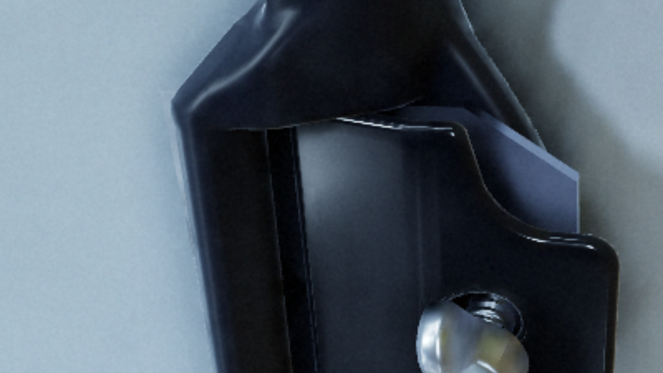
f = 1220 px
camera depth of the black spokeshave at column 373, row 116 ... 11 cm
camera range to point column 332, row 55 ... 11 cm
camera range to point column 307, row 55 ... 11 cm
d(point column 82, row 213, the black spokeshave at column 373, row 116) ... 4 cm
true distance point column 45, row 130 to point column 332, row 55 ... 3 cm
